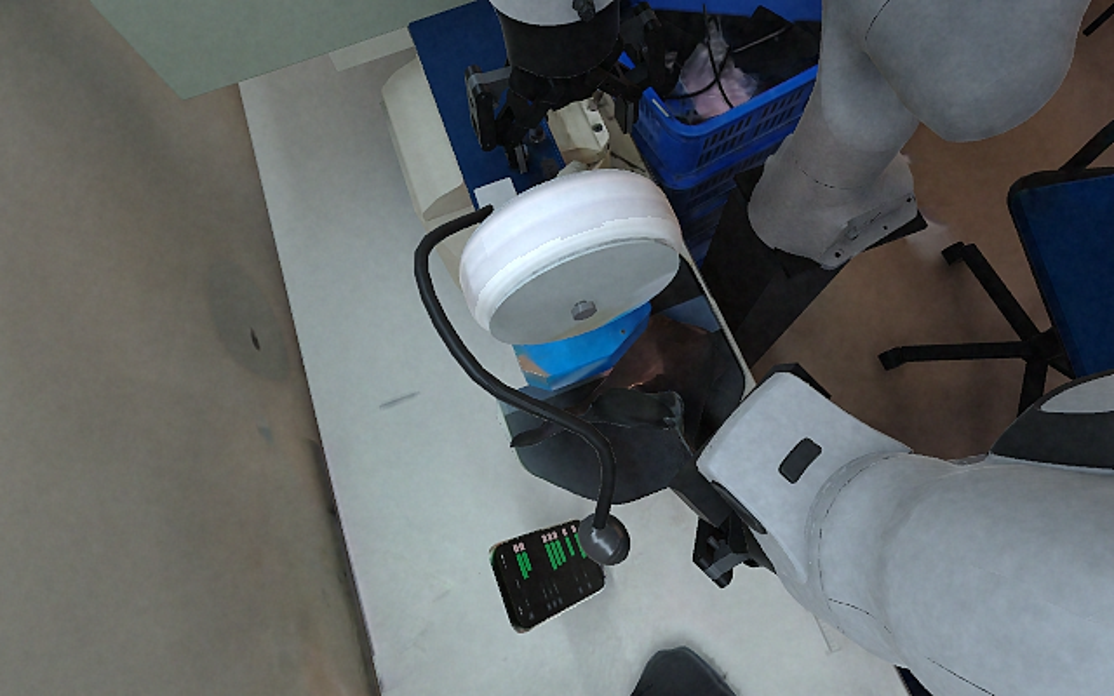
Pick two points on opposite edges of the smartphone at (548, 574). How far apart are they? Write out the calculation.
Real span ≈ 8.2 cm
Edges: (533, 530), (561, 613)
Span in the image = √((561 − 533)² + (613 − 530)²) = 88 px
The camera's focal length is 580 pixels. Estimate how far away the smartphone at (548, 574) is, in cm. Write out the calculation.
Distance = focal length × real span / span in the image = 580 × 8.2 / 88 = 54.0 cm
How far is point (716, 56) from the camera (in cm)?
105.8
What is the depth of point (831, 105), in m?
0.587
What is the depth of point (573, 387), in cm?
57.2
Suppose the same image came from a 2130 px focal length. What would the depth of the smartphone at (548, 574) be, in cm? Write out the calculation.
Distance = focal length × real span / span in the image = 2130 × 8.2 / 88 = 198.5 cm
